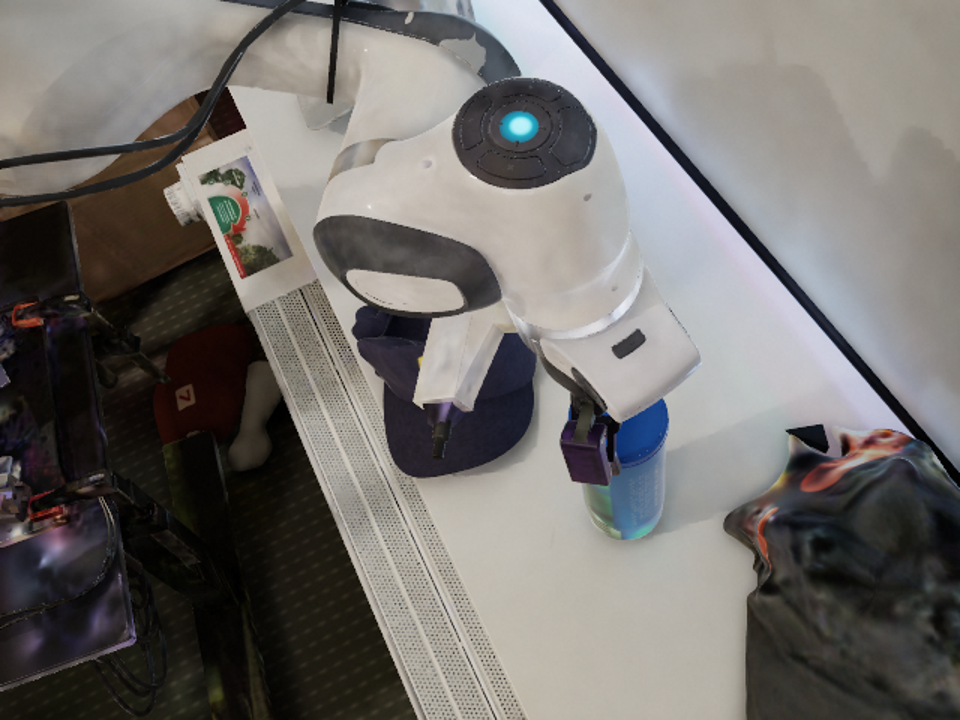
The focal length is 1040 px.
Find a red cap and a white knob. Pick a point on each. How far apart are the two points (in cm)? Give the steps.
Red cap: at (216, 398), depth ≈ 196.9 cm
White knob: at (180, 194), depth ≈ 150.8 cm
Gap in the image plane ≈ 31.9 cm
Depth gap = 196.9 − 150.8 = 46.1 cm
Straight-line distance = √(gap in the image plane² + depth gap²) = √(31.9² + 46.1²) = 56.1 cm
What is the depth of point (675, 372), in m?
0.603
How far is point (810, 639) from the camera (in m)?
0.880
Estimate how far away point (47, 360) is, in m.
1.215
